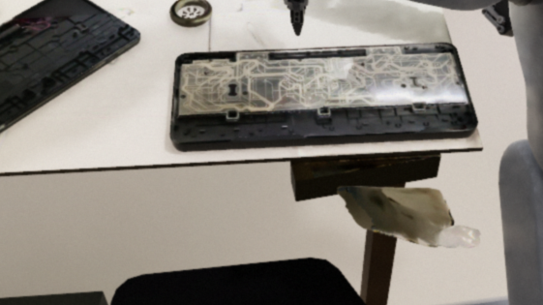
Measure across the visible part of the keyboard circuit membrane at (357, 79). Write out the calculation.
Real size ≈ 42.9 cm
Edges: (181, 88), (456, 75)
Size in the image = √((456 - 181)² + (88 - 75)²) = 275 px
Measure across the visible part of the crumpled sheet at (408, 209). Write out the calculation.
Real size ≈ 8.0 cm
Edges: (408, 241), (409, 188)
Size in the image = √((409 - 408)² + (241 - 188)²) = 53 px
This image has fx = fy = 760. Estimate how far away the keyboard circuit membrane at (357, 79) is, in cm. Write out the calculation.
Distance = focal length × real size / size in the image = 760 × 42.9 / 275 = 118.6 cm
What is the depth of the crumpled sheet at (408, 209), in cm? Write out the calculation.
Distance = focal length × real size / size in the image = 760 × 8.0 / 53 = 114.7 cm
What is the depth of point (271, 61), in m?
1.203
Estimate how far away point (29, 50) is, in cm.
122.7
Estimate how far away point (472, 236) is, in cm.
110.6
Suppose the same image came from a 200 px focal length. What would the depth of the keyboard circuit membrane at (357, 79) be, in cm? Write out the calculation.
Distance = focal length × real size / size in the image = 200 × 42.9 / 275 = 31.2 cm
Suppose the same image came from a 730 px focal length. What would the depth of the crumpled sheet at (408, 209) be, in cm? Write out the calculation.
Distance = focal length × real size / size in the image = 730 × 8.0 / 53 = 110.2 cm
